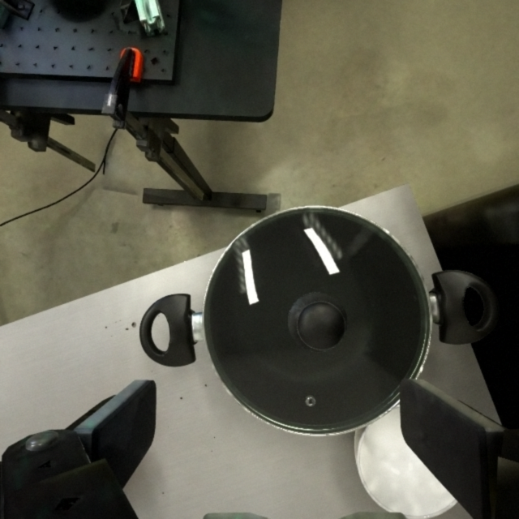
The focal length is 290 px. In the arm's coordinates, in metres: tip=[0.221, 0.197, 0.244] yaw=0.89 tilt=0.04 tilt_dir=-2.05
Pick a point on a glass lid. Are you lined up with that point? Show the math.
Glass lid: pixel (311, 336)
Spot straight below the gripper: (272, 319)
Error right in the picture ~ 0.036 m
Error up in the picture ~ -0.011 m
Picture right, in the arm's axes = (cos(yaw), sin(yaw)) = (cos(0.89), sin(0.89)) = (0.629, 0.777)
Picture up, in the arm's axes = (-sin(yaw), cos(yaw)) = (-0.777, 0.629)
Move = error right * picture right + error up * picture up = 0.036 * (0.629, 0.777) + (-0.011) * (-0.777, 0.629) = (0.031, 0.021) m
Goal = tip + move = (0.221, 0.197) + (0.031, 0.021) = (0.252, 0.218) m
Distance to move = sqrt(0.031**2 + 0.021**2) = 0.037 m
Lined up (within 0.02 m)? 0.037 >= 0.02, so no
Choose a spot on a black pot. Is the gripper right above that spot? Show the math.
Black pot: pixel (451, 284)
Spot straight below the gripper: (272, 319)
Error right in the picture ~ 0.194 m
Error up in the picture ~ 0.036 m
Picture right, in the arm's axes = (cos(yaw), sin(yaw)) = (cos(0.89), sin(0.89)) = (0.629, 0.777)
Picture up, in the arm's axes = (-sin(yaw), cos(yaw)) = (-0.777, 0.629)
Move = error right * picture right + error up * picture up = 0.194 * (0.629, 0.777) + 0.036 * (-0.777, 0.629) = (0.094, 0.173) m
Goal = tip + move = (0.221, 0.197) + (0.094, 0.173) = (0.315, 0.370) m
Distance to move = sqrt(0.094**2 + 0.173**2) = 0.197 m
Lined up (within 0.02 m)? 0.197 >= 0.02, so no
